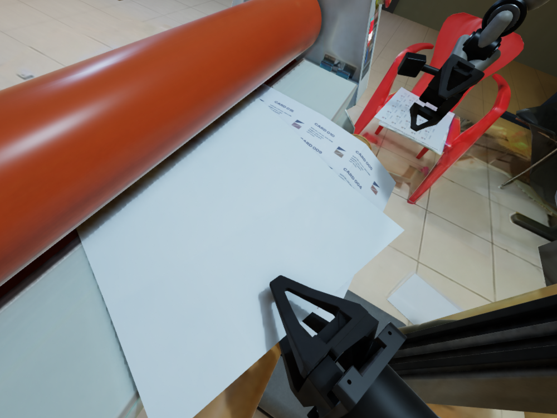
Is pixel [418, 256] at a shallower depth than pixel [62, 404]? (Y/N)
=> N.
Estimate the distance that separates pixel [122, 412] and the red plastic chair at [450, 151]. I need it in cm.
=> 161.9 cm.
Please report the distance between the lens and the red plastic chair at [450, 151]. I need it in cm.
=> 136.4 cm.
